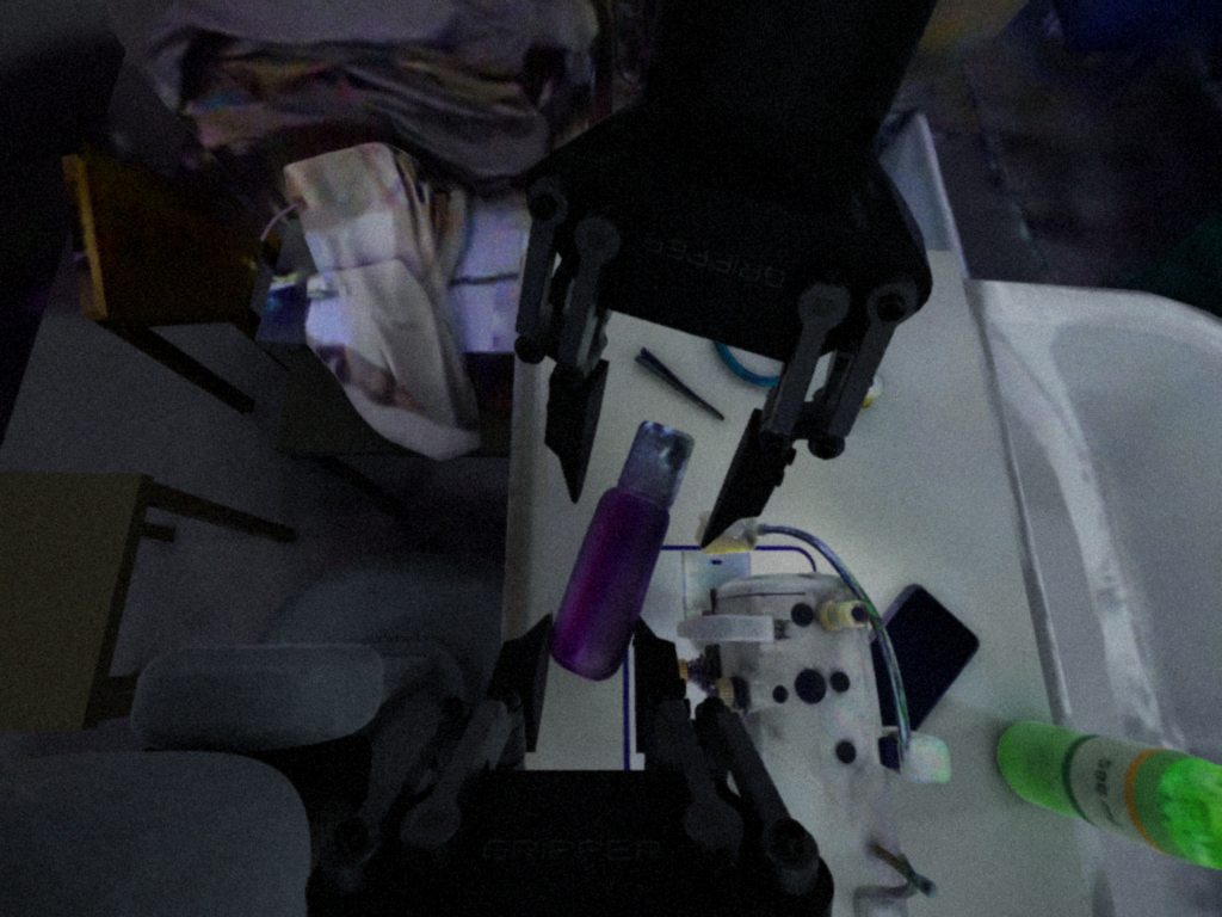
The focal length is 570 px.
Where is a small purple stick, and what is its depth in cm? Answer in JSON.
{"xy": [588, 631], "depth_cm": 20.3}
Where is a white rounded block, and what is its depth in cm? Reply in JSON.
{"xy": [918, 757], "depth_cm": 29.7}
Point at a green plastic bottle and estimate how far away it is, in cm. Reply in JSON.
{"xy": [1074, 769], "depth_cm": 43.5}
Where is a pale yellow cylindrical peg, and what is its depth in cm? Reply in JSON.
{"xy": [845, 615], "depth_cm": 29.6}
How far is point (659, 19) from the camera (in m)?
0.106
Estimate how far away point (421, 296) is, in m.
0.871
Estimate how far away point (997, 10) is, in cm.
98.0
